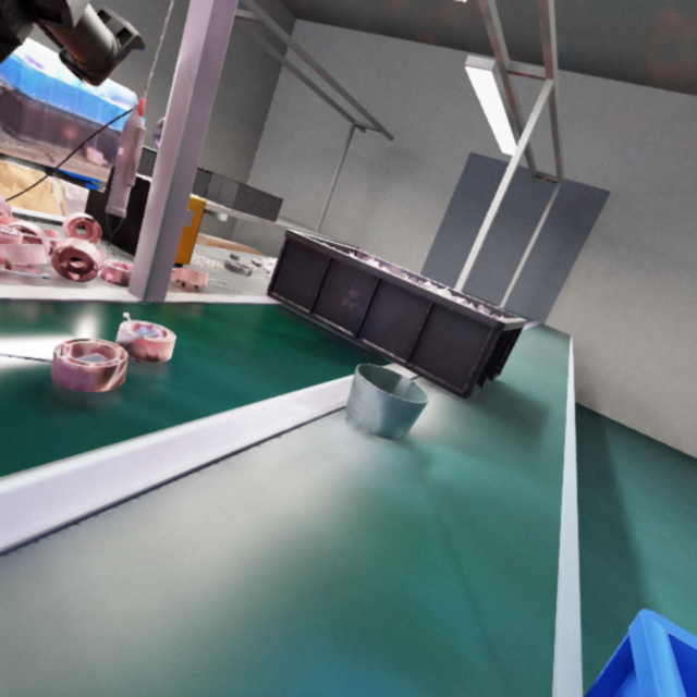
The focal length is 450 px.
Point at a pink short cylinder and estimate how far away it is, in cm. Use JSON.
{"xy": [69, 245], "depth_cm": 58.3}
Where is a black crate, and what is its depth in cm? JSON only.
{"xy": [347, 288], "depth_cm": 87.8}
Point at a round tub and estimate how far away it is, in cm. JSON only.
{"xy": [384, 399], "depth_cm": 49.2}
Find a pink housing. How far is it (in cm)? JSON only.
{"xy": [74, 368], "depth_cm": 36.0}
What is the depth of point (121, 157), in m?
0.762
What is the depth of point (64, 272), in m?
0.613
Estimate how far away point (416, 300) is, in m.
0.812
